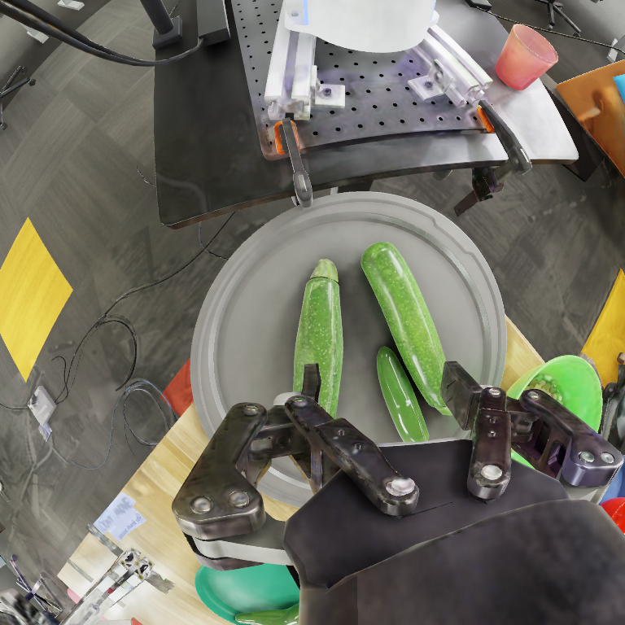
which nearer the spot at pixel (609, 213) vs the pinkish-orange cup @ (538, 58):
The pinkish-orange cup @ (538, 58).
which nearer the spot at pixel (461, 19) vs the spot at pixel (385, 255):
The spot at pixel (385, 255).
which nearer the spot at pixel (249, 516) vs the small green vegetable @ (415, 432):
The spot at pixel (249, 516).
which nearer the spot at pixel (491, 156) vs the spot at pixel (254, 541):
The spot at pixel (254, 541).
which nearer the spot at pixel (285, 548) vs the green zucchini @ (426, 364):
The spot at pixel (285, 548).
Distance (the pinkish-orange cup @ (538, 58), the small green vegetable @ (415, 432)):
480 mm.
